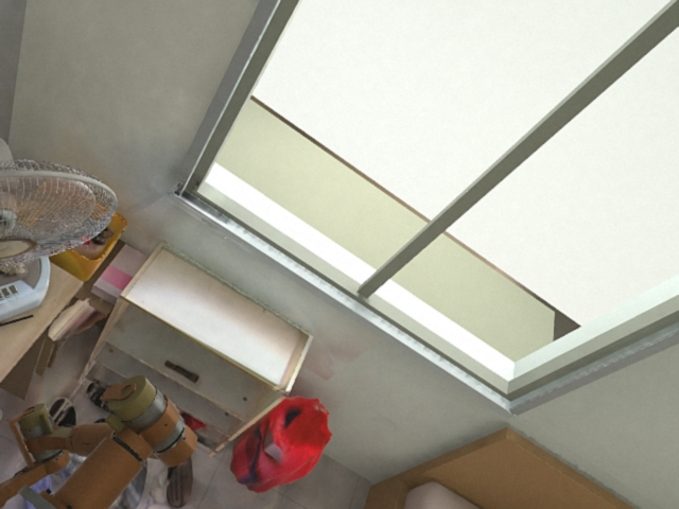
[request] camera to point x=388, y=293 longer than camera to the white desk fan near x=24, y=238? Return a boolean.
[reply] True
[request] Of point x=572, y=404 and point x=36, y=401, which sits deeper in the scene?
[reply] point x=36, y=401
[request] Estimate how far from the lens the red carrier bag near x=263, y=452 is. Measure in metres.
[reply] 2.05
